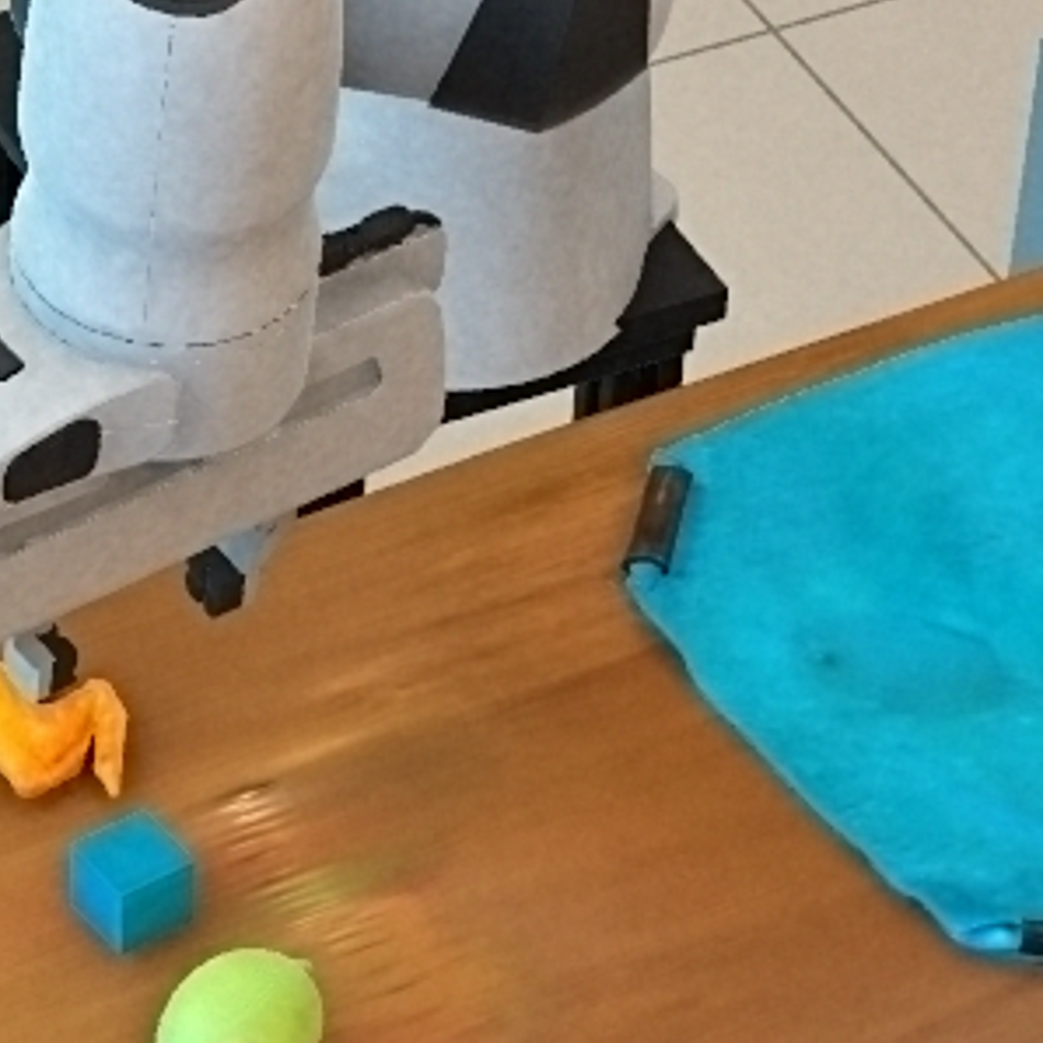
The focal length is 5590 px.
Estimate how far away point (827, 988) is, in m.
1.750
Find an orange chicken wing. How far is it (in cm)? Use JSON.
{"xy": [29, 729], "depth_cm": 181.8}
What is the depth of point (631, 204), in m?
2.041
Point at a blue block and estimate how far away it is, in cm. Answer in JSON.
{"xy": [145, 890], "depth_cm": 175.3}
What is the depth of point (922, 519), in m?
1.909
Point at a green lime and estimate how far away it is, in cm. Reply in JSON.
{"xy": [271, 999], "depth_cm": 169.2}
